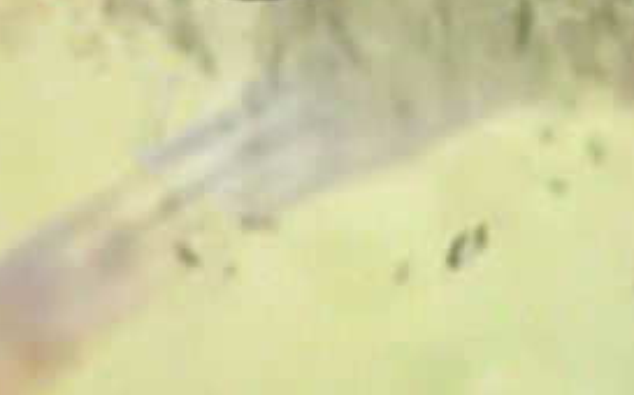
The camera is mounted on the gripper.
How far from the camera would you say the spot at pixel (323,368) is? (Unit: mm) Answer: 219 millimeters
Estimate how far from the lens the spot at pixel (140,254) is. (Unit: mm) Answer: 220 millimeters
what is distance between the spot at pixel (495,187) and the spot at pixel (419,233)
(Unit: mm) Answer: 11 millimeters
I need to know: is the spot at pixel (91,19) over 500 millimeters from the camera? Write 1 for yes and 0 for no. Answer: 0
Depth to the spot at pixel (419,233), please. (Unit: mm) Answer: 214 millimeters
For this image, determine the depth of the spot at pixel (625,333). (Unit: mm) Answer: 213 millimeters
Depth reading at the spot at pixel (495,187)? (Unit: mm) Answer: 211 millimeters
